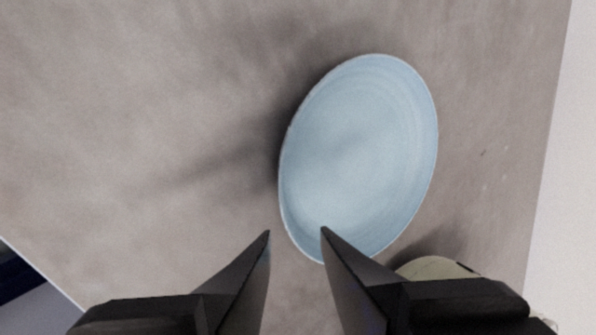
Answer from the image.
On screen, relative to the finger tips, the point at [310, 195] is higher.
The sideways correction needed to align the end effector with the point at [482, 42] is 25.2 cm right.
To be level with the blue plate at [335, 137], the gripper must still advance 10.0 cm.
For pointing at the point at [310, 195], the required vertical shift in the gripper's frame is down.
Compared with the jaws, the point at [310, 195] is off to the right.
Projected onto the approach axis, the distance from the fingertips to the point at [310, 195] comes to 8.8 cm.
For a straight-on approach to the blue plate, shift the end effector 4.1 cm right and 4.1 cm up.
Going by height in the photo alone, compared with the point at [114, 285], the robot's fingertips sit higher.
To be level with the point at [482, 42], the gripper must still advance 21.2 cm.
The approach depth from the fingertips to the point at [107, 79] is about 3.1 cm.
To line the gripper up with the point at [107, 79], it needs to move 10.4 cm left.
